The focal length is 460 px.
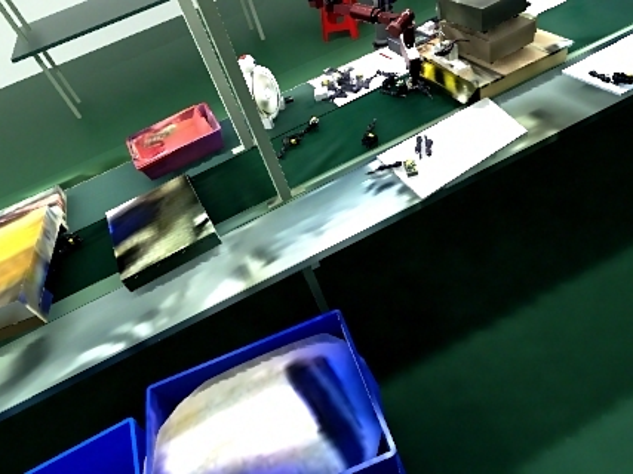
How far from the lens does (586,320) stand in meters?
1.883

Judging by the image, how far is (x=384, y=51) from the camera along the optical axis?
2.330 metres

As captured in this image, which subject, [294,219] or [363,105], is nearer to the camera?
[294,219]

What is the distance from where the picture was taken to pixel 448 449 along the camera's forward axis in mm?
1689

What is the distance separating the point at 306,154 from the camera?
1.871m

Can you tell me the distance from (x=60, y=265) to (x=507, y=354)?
1821 millimetres

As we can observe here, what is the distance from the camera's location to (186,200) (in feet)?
5.727

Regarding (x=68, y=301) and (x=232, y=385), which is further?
(x=68, y=301)

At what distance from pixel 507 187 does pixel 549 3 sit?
0.939 m

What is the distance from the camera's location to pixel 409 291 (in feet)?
7.313

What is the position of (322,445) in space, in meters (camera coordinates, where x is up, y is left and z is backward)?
(-0.509, -0.015, -1.115)

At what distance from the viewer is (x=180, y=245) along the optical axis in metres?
1.570

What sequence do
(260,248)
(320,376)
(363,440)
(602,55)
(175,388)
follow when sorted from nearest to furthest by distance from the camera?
1. (363,440)
2. (320,376)
3. (175,388)
4. (260,248)
5. (602,55)

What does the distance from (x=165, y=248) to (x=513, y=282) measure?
1544mm

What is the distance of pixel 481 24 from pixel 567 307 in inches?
48.65

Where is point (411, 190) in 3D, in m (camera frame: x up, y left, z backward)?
(0.160, -0.325, -1.550)

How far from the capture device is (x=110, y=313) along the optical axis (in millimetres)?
1523
